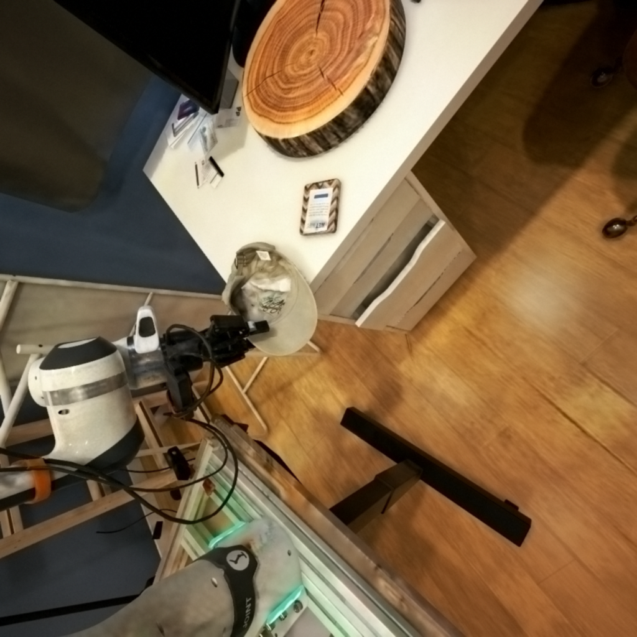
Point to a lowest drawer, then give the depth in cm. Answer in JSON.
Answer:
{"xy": [422, 304], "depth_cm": 119.5}

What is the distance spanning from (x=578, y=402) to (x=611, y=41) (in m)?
1.099

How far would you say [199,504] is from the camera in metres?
0.770

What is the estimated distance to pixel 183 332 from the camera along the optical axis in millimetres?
593

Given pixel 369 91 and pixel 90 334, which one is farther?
pixel 90 334

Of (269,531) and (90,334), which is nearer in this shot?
(269,531)

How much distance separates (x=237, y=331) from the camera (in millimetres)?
631

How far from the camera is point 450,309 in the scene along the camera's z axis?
1.262m

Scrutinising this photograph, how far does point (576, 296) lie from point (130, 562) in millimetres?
2261

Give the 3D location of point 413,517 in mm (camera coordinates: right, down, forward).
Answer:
(339, 708, 1256)

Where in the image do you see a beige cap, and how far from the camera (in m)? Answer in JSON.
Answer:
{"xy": [292, 312], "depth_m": 0.679}

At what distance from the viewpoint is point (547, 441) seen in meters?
1.064

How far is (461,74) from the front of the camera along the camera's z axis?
0.562 meters

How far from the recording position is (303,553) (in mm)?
583

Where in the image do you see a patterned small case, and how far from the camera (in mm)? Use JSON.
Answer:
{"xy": [334, 206], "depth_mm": 656}

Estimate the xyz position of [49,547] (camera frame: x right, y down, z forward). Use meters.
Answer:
(-1.235, 1.049, 1.622)

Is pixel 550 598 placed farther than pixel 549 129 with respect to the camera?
No

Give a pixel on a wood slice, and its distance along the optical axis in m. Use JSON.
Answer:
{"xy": [305, 53], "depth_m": 0.659}

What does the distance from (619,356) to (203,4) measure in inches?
51.83

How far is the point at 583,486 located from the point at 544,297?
55.5 cm

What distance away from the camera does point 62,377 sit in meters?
0.429
